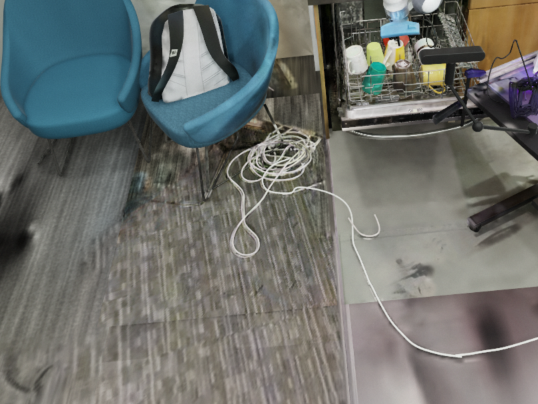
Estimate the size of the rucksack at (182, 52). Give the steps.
True span ≈ 41.4 cm
Edges: (168, 7), (196, 95)
Apparent span = √((196 − 168)² + (95 − 7)²) = 92 px
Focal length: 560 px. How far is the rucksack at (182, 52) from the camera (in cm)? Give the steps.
Distance from the camera = focal length × true span ÷ apparent span = 560 × 41.4 ÷ 92 = 252.0 cm
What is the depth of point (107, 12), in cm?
280.7
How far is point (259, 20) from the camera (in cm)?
252.0
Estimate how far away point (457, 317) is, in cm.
223.8
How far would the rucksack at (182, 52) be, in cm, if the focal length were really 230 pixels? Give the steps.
Distance from the camera = focal length × true span ÷ apparent span = 230 × 41.4 ÷ 92 = 103.5 cm
